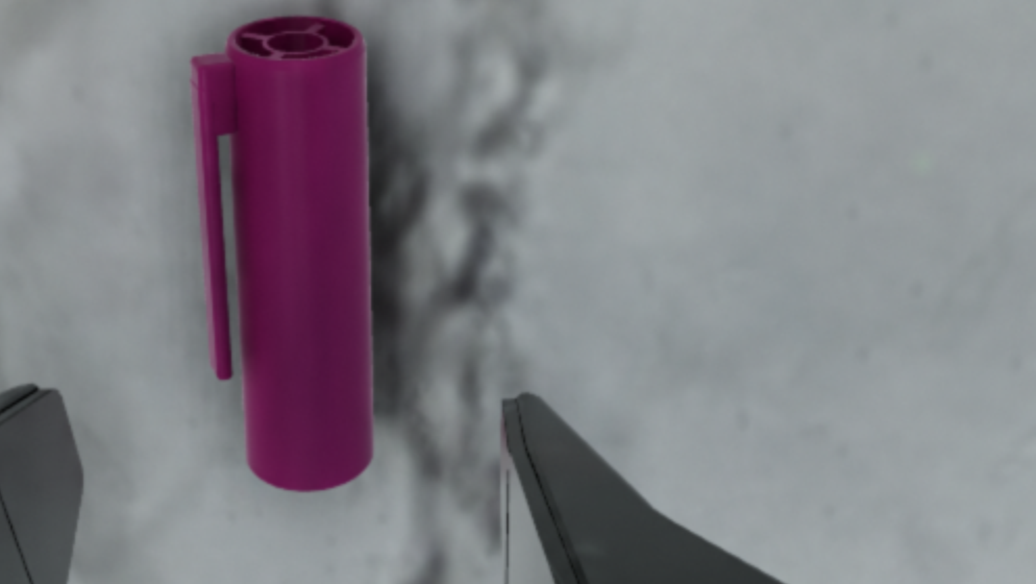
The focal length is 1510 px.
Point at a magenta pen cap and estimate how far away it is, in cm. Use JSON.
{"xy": [288, 169], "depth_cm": 13.1}
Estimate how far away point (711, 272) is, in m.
0.151
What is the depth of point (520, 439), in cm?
9.7
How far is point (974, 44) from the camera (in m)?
0.140
